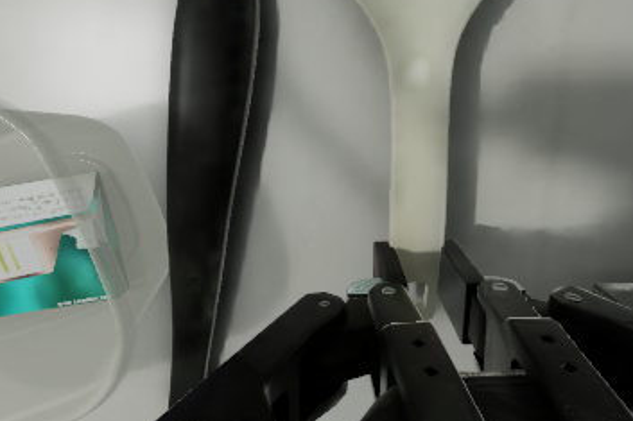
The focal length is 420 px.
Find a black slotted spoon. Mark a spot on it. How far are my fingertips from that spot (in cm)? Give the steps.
Where the fingertips would meet: at (413, 264), depth ≈ 16.7 cm
Black slotted spoon: at (201, 140), depth ≈ 16.9 cm
Ahead = object depth - fingertip depth = 16.9 - 16.7 = 0.2 cm
Right of the fingertips ≈ -8.5 cm
Down from the fingertips ≈ -4.9 cm
Total distance = √(ahead² + right² + down²) = √(0.2² + (-8.5)² + (-4.9)²) = 9.8 cm
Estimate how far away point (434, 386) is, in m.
0.077
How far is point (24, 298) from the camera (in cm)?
18.4
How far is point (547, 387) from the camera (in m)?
0.078
